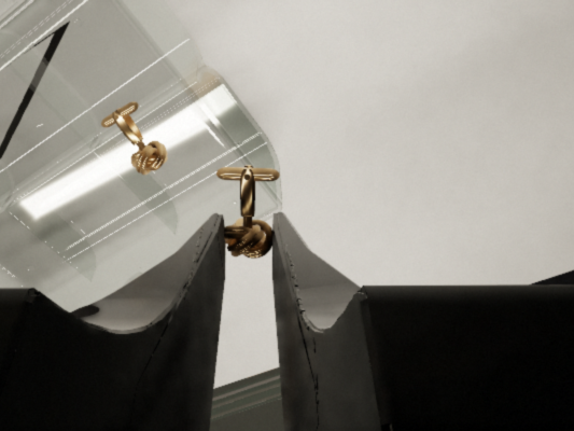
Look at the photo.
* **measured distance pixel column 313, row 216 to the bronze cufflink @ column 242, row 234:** 14.8 cm
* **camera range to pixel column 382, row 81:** 24.5 cm
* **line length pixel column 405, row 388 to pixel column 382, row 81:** 23.0 cm
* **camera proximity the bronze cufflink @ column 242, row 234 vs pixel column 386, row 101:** The bronze cufflink @ column 242, row 234
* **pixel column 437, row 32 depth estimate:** 23.3 cm
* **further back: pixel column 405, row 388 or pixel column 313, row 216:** Pixel column 313, row 216
